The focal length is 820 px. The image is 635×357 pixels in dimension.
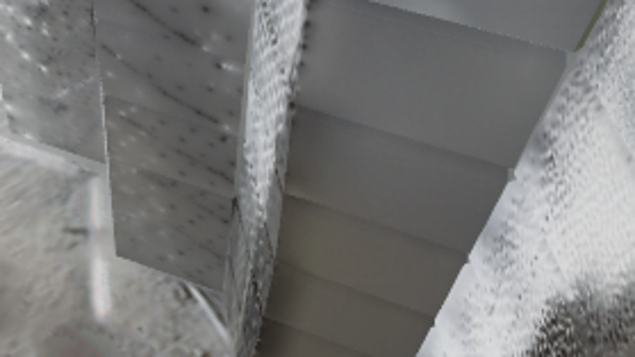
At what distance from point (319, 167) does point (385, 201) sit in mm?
42

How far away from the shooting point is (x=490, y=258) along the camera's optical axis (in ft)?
1.490

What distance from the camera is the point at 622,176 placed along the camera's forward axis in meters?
0.343

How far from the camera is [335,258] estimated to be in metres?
0.521

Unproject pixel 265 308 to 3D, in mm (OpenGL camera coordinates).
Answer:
(-39, -95, -591)

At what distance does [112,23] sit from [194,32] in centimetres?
6.6

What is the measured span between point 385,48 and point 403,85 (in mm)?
22

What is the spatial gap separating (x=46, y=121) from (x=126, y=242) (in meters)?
0.167

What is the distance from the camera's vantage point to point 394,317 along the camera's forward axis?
54.8cm

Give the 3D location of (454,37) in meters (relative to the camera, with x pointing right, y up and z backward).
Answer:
(0.059, 0.062, -0.380)

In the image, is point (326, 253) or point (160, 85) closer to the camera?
point (326, 253)

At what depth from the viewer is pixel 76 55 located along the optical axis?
2.456 feet

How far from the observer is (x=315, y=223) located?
0.502 meters

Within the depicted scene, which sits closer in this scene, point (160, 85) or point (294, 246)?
point (294, 246)

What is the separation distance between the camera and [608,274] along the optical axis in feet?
1.165

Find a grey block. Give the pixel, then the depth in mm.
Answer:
(483, 94), 397 mm

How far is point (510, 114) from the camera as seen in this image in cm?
40.1
